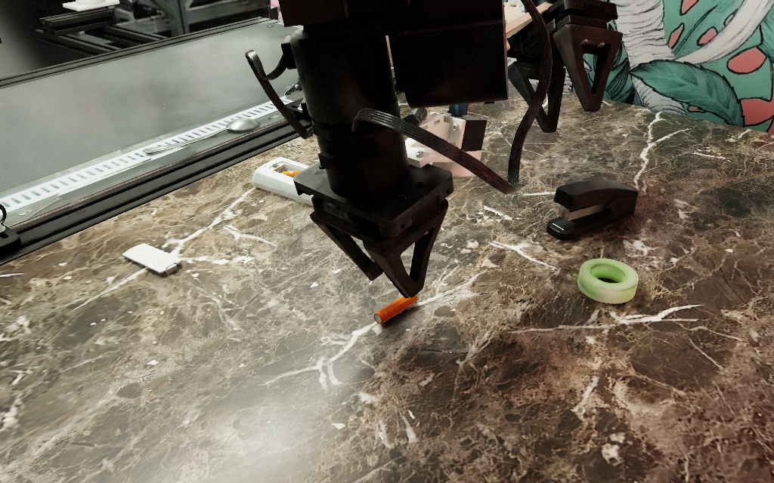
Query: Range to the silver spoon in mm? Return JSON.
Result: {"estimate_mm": 843}
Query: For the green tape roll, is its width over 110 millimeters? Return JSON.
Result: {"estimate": false}
